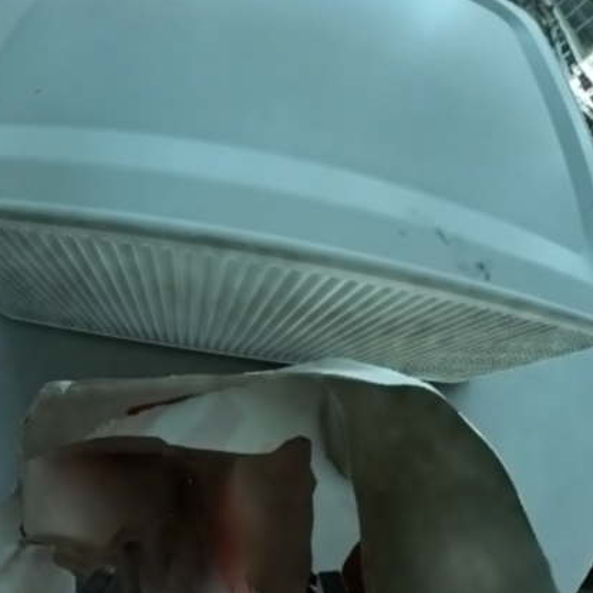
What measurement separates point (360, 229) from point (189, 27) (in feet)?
0.350

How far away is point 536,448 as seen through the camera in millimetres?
307

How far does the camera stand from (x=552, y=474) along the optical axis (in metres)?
0.306

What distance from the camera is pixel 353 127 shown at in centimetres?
13.2

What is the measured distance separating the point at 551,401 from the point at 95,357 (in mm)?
402

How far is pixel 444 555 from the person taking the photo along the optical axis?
0.344 ft

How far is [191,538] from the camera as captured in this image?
0.154 m

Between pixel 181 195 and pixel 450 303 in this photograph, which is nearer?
pixel 181 195

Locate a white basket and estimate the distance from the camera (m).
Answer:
(67, 137), 0.101 m

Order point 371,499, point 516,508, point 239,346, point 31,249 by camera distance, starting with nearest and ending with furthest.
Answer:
point 516,508 < point 31,249 < point 371,499 < point 239,346

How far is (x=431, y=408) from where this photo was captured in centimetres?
11.1

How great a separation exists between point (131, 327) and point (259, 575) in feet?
0.486

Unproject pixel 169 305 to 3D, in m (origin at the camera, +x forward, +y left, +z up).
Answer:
(0.160, 0.054, -0.003)

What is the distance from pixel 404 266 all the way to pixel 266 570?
0.136 m

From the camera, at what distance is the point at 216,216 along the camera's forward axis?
10.3cm

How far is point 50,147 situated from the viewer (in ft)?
0.317

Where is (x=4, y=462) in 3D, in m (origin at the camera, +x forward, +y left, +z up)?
(0.191, 0.191, -0.110)

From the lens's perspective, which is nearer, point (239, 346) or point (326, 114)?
point (326, 114)
